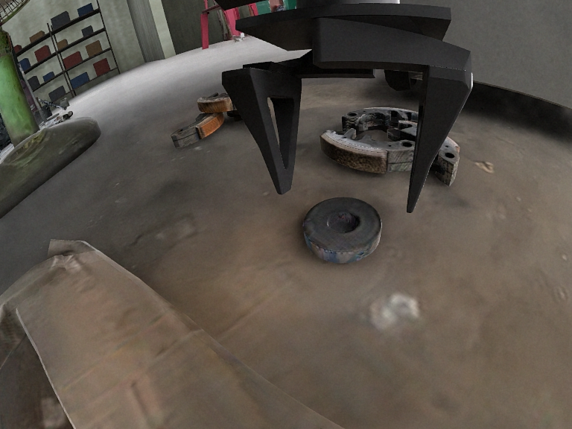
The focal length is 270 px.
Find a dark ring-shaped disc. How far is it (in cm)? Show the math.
Pixel: (350, 226)
Edge pixels: (303, 229), (381, 229)
Span in the image = 381 - 303 = 78 px
Physical span ≈ 4.5 cm
Depth = focal length * physical span / span in the image = 270 * 4.5 / 78 = 15.6 cm
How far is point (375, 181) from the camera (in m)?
0.199
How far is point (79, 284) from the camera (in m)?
0.126
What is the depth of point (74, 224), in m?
0.231
